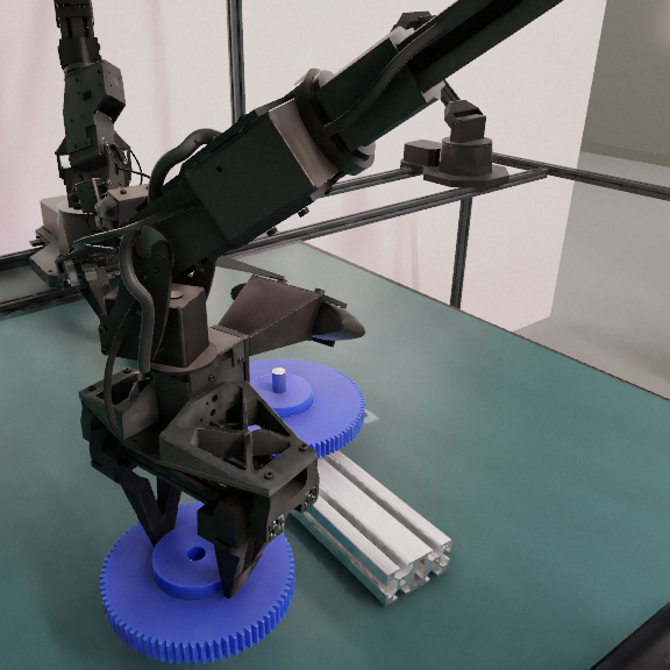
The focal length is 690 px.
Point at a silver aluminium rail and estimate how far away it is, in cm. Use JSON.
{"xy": [392, 551], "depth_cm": 48.0}
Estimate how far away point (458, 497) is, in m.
0.57
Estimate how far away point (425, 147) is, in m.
1.46
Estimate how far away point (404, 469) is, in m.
0.60
